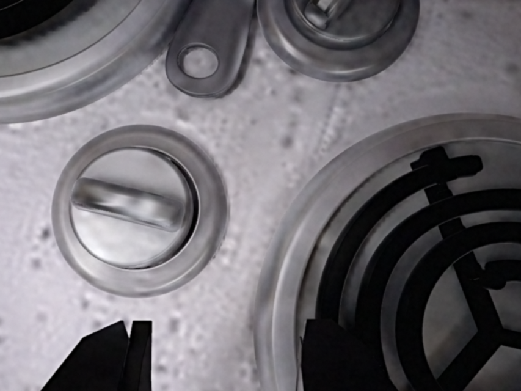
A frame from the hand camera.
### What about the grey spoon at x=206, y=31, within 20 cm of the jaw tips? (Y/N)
Y

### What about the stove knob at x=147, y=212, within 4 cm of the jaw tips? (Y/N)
N

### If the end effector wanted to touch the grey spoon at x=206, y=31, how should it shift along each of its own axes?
left 0.6 cm / up 5.0 cm / forward 9.3 cm

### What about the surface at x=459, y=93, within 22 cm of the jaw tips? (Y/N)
Y

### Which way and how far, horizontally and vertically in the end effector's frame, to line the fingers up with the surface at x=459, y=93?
right 7.8 cm / up 3.1 cm

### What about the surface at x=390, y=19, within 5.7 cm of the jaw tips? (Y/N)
N

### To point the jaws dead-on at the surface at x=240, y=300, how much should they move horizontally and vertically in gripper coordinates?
right 0.5 cm / down 2.4 cm

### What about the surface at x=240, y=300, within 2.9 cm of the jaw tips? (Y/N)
N

